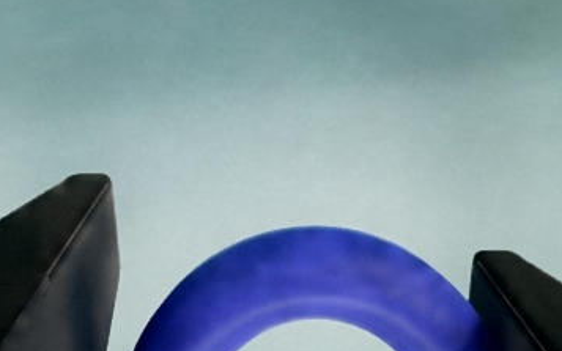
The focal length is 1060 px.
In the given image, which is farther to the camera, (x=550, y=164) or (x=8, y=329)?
(x=550, y=164)

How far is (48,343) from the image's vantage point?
0.266ft

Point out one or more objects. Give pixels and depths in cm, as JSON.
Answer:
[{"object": "blue ring-ended strip", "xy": [207, 328], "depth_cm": 8.7}]

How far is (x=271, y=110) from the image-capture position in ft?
0.446

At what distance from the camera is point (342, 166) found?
0.140 meters

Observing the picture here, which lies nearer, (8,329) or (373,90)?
(8,329)

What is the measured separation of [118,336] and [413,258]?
0.242 feet

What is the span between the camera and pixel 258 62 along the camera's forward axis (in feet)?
0.436

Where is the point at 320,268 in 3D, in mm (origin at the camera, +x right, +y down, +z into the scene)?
(3, 8, 86)

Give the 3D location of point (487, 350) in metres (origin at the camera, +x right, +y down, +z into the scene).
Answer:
(0.018, 0.015, 0.092)

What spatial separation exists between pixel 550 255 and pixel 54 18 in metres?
0.075

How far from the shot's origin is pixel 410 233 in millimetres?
146

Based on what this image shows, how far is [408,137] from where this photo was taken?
0.139 meters

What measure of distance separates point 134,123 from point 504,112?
48mm

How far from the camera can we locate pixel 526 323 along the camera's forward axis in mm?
86

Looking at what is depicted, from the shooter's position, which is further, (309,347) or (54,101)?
(309,347)

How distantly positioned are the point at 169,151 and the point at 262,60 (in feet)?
0.058

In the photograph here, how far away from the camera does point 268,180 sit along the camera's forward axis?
0.462ft
